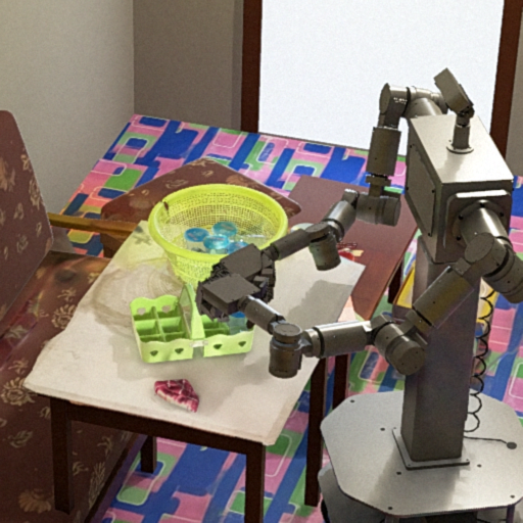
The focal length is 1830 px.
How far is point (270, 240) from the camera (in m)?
4.694
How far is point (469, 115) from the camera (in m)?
4.323
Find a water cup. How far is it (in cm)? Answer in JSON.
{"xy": [197, 239], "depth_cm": 484.5}
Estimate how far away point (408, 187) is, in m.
4.574
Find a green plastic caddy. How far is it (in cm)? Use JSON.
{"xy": [170, 326], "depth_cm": 462.2}
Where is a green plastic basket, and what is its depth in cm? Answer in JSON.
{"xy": [282, 230], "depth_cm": 473.3}
